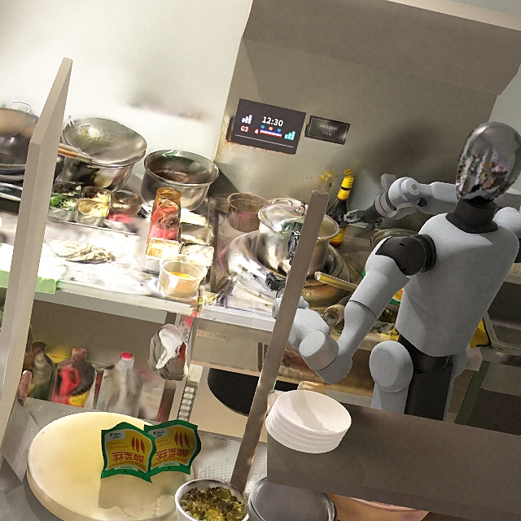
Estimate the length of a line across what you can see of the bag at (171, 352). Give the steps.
True size ≈ 11.6 cm
Edge pixels: (149, 352), (187, 352)
Size in pixels = 187 - 149 = 38 px
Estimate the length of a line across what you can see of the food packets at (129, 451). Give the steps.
True size ≈ 11.8 cm
Edge pixels: (101, 449), (154, 454)
Size in pixels = sqrt((154 - 101)^2 + (454 - 449)^2) = 53 px
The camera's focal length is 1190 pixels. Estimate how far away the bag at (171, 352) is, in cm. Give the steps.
Depth = focal length * true size / size in pixels = 1190 * 11.6 / 38 = 363.3 cm
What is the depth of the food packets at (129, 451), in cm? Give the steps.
Depth = focal length * true size / size in pixels = 1190 * 11.8 / 53 = 264.9 cm
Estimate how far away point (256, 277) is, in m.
3.841
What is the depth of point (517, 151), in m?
3.025
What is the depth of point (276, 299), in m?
3.292
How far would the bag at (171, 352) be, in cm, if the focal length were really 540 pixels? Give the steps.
Depth = focal length * true size / size in pixels = 540 * 11.6 / 38 = 164.8 cm
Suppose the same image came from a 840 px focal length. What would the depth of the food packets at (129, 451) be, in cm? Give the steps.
Depth = focal length * true size / size in pixels = 840 * 11.8 / 53 = 187.0 cm
